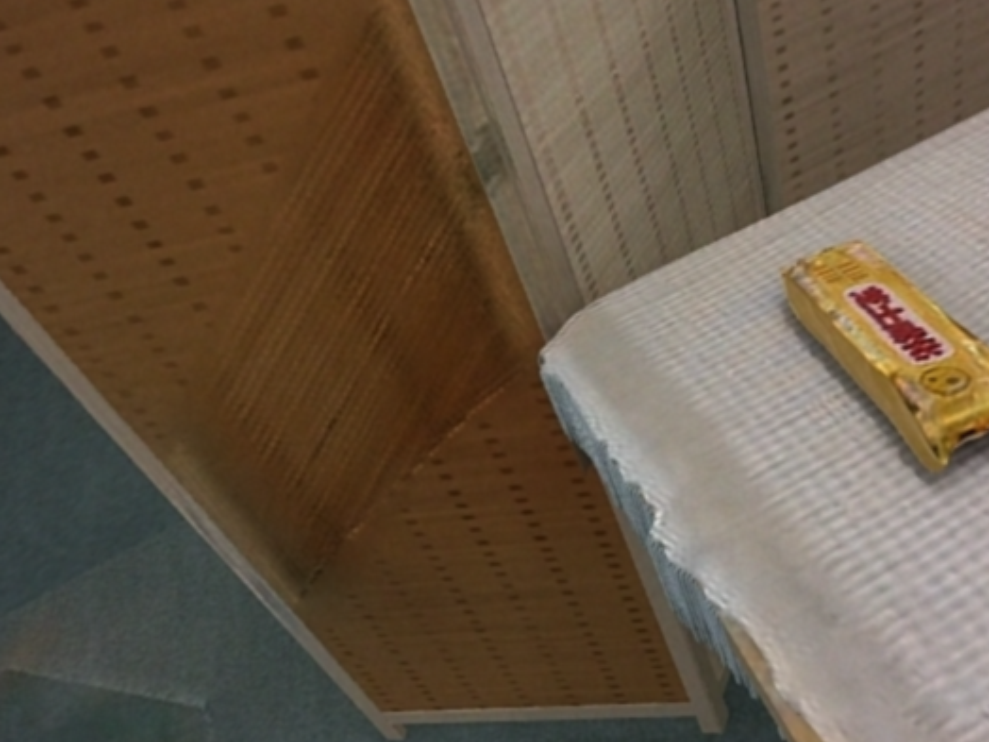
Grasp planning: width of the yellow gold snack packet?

2.5 inches

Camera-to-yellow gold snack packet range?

18.4 inches

